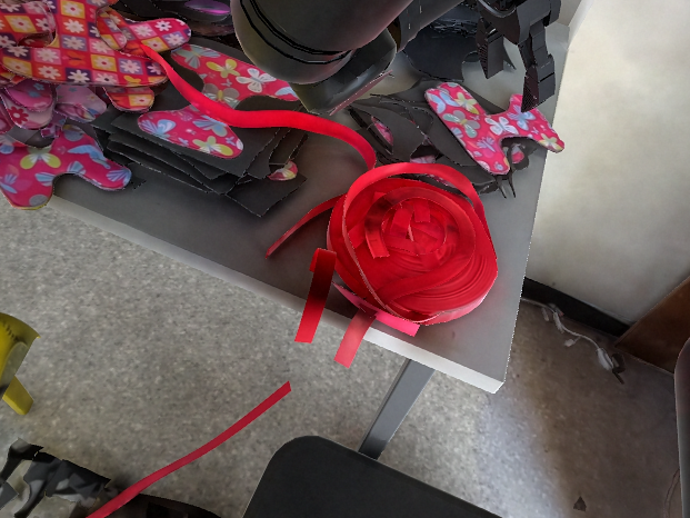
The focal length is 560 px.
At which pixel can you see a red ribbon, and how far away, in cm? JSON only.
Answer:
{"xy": [437, 266], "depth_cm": 61.0}

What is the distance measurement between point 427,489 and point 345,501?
0.408 feet

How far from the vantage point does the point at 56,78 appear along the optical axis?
2.017 ft

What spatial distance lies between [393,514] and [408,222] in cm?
42.6

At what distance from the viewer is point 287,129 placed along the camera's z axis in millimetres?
688

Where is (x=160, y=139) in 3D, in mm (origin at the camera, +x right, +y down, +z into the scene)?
(-205, -133, 627)

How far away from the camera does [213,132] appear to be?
0.65 m

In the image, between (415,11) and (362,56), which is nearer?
(362,56)

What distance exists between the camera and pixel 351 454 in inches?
32.81

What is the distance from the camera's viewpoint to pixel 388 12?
26.2cm

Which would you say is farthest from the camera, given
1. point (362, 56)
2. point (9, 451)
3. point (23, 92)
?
point (9, 451)

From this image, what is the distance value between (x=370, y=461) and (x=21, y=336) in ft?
1.75

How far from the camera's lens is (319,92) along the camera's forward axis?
365 mm

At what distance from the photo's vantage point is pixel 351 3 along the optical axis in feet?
0.81

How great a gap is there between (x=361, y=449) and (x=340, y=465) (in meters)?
0.10

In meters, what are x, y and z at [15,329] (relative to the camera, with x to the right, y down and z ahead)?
(-0.463, 0.099, 0.793)

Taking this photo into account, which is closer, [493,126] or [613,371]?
[493,126]

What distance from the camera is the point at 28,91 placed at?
607 mm
